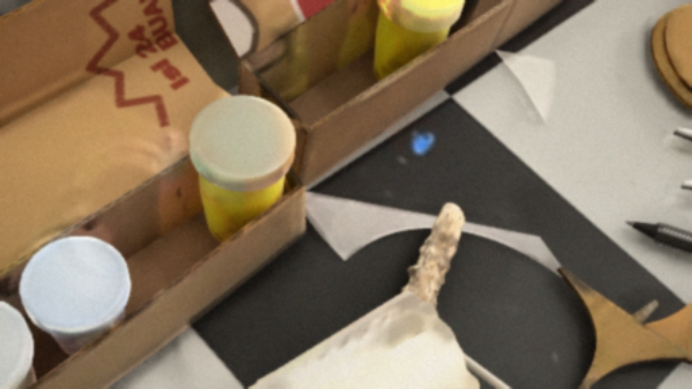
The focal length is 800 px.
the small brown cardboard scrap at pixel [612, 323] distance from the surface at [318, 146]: 0.113 m.
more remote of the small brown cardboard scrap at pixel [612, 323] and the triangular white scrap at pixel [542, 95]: The triangular white scrap.
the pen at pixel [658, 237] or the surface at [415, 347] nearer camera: The surface at [415, 347].
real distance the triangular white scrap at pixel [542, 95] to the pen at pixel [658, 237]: 0.074 m.
